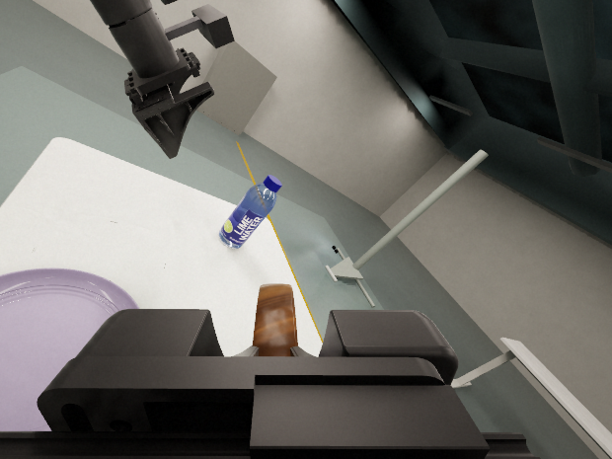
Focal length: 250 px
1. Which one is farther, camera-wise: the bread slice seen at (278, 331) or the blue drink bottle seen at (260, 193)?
The blue drink bottle
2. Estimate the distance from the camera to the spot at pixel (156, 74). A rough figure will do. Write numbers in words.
Twenty-eight centimetres
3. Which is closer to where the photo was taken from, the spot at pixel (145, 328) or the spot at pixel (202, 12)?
The spot at pixel (145, 328)
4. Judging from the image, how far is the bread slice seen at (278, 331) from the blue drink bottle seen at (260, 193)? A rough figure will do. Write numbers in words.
Forty-five centimetres
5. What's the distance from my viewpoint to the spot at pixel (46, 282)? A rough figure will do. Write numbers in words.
Twenty-nine centimetres
